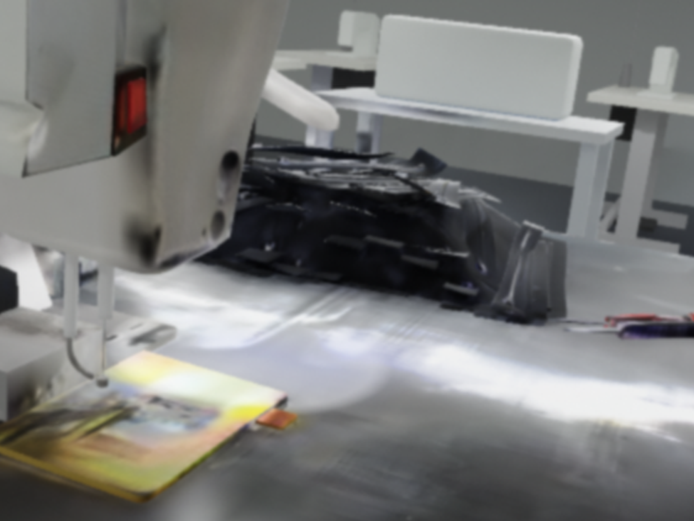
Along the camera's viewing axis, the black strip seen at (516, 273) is 728 mm out.
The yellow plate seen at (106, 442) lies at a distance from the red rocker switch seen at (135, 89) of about 163 mm.
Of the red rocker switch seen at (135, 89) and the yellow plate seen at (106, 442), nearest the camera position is the red rocker switch.
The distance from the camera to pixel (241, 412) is 455 mm.
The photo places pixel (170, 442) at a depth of 417 mm.
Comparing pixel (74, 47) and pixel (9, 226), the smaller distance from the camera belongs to pixel (74, 47).
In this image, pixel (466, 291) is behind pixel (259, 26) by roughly 271 mm.
